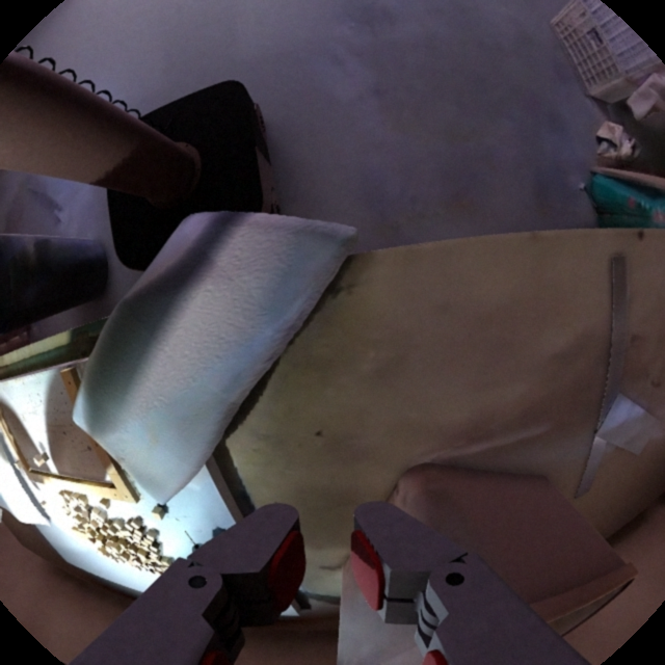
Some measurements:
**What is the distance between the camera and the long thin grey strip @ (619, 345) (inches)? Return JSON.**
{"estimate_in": 7.9}

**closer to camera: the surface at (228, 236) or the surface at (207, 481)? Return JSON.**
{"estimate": "surface at (228, 236)"}

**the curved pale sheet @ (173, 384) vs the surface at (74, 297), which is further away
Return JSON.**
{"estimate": "surface at (74, 297)"}

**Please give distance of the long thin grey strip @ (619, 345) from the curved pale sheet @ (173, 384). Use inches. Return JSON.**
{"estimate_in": 16.1}

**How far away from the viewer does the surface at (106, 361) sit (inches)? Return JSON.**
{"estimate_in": 7.0}

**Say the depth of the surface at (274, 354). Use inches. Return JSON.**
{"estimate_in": 7.1}

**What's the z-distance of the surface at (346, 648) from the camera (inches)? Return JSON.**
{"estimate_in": 5.9}

